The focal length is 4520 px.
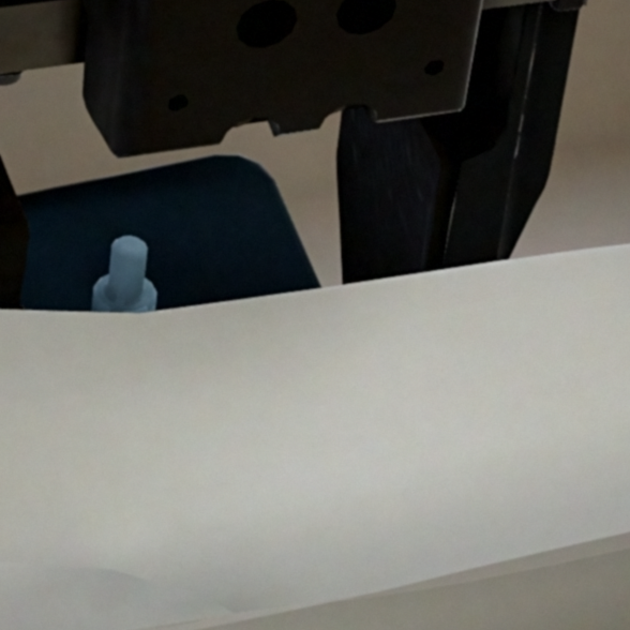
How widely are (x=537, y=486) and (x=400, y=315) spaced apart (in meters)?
0.024

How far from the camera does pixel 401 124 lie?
0.485m

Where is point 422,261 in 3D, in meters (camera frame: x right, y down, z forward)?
(0.012, -0.006, 0.487)

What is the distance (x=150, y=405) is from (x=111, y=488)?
11mm

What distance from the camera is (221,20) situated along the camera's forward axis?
0.424 meters

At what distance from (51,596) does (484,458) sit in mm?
46

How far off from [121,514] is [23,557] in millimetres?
11

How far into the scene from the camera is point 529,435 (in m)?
0.438

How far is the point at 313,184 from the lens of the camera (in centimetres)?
55.3

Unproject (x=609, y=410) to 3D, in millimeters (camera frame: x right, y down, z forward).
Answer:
(29, 9, 441)

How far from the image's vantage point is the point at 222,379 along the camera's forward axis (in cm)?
43.9

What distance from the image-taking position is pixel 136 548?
42.4cm

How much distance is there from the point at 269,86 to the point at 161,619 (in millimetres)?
53

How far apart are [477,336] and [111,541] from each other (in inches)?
1.79

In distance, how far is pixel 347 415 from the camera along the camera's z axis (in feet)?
1.433

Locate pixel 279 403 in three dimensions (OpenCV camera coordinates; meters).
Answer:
(-0.003, 0.009, 0.437)

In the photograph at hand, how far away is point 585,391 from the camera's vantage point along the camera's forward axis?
17.40 inches

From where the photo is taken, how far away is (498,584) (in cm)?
43.8
